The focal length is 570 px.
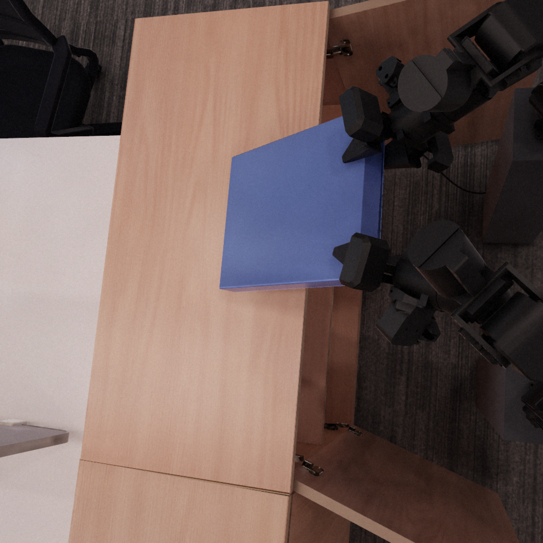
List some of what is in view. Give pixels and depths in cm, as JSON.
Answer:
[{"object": "cabinet door", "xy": [376, 500], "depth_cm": 106.1}]

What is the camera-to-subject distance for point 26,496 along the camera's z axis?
1.266m

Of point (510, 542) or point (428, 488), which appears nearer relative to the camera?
point (510, 542)

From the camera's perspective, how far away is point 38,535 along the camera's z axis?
1.244 m

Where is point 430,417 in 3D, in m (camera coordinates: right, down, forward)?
(0.486, 0.445, 1.750)

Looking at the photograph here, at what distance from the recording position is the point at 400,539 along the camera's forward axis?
0.923 meters

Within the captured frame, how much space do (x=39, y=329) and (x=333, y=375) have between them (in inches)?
34.68

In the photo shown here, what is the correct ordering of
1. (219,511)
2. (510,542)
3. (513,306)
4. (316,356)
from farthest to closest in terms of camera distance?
(316,356) → (510,542) → (219,511) → (513,306)

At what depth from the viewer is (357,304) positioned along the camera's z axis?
1.792 m

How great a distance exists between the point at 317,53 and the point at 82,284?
28.21 inches

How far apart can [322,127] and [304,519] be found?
28.42 inches

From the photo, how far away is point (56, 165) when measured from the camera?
137.6 cm

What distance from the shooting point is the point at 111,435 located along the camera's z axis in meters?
1.070

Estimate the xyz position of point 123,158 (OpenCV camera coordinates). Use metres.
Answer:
(-0.297, -0.228, 1.153)

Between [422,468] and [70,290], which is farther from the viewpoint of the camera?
[422,468]

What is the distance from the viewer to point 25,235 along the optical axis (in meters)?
1.371

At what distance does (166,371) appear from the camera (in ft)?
3.472

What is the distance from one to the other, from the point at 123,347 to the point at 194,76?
55.0 centimetres
